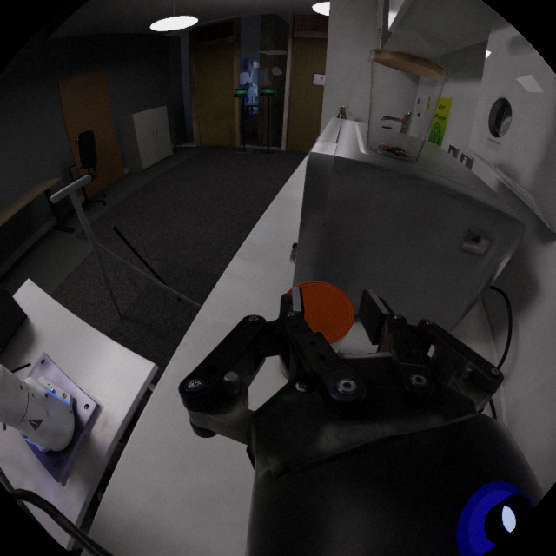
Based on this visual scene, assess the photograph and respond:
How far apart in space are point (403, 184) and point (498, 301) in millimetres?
387

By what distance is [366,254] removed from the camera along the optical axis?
0.281 metres

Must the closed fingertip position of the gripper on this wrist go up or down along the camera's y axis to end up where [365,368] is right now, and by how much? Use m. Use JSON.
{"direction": "down", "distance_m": 0.019}

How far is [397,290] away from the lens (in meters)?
0.305

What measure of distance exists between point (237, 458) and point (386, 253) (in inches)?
12.30

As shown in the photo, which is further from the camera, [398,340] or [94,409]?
[94,409]

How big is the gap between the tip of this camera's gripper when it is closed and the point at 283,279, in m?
0.284

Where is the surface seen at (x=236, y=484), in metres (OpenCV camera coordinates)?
(-0.049, 0.245, 0.204)

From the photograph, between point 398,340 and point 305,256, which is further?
point 305,256

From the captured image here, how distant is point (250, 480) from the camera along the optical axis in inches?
8.22

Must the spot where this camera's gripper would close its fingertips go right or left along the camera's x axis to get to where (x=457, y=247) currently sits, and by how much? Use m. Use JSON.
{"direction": "right", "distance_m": 0.181}

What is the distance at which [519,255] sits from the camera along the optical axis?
0.289m

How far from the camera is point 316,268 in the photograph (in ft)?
1.046

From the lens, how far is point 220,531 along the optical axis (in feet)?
0.511

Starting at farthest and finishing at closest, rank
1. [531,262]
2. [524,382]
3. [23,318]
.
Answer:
[23,318] > [531,262] > [524,382]

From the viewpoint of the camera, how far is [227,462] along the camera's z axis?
22.4 centimetres

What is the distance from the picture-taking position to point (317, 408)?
6.5 cm

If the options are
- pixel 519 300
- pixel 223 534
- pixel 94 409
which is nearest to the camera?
pixel 223 534

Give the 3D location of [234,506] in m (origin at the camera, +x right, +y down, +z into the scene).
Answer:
(-0.050, 0.267, 0.183)

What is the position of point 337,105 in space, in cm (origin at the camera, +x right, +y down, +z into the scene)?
(37.5, -108.7, 119.0)

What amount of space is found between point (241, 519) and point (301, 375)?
267mm

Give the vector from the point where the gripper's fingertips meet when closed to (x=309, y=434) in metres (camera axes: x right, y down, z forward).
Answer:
(-0.028, 0.028, -0.108)

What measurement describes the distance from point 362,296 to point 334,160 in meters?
0.146

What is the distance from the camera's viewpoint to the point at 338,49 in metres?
0.915

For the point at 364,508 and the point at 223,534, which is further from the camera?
the point at 223,534

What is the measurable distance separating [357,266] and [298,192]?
49.8 centimetres

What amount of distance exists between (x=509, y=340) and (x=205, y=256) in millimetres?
1906
